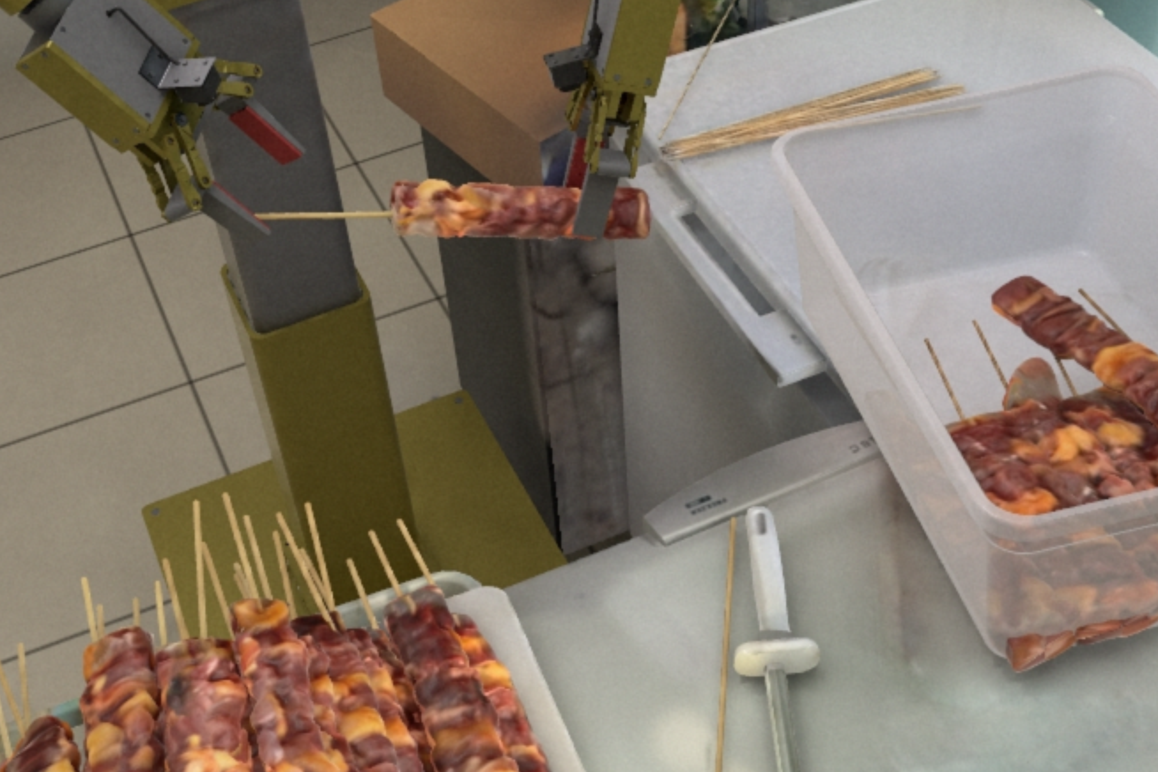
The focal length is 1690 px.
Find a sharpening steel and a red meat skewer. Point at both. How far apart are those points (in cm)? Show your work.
Sharpening steel: pixel (769, 654), depth ≈ 120.3 cm
Red meat skewer: pixel (356, 717), depth ≈ 113.1 cm
Difference in the image plane ≈ 29.2 cm
Depth difference = 120.3 - 113.1 = 7.2 cm
Distance = √(difference in the image plane² + depth difference²) = √(29.2² + 7.2²) = 30.1 cm
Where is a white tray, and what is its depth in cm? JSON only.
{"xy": [494, 611], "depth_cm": 126.5}
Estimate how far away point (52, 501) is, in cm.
278.9
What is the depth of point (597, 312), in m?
2.224
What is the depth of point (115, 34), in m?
1.125
